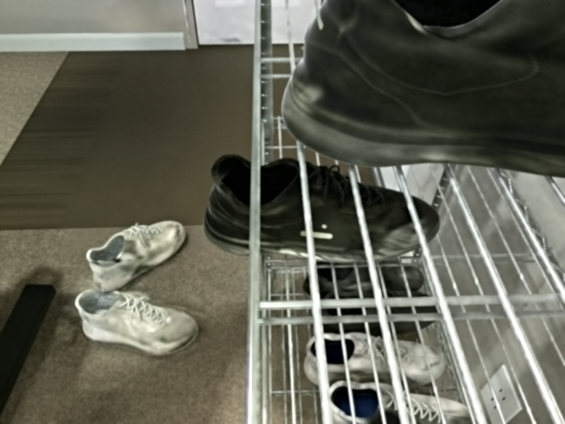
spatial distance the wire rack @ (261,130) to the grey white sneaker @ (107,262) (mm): 619
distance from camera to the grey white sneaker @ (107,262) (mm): 1143
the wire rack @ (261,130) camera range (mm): 775
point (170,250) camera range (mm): 1287
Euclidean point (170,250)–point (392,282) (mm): 639
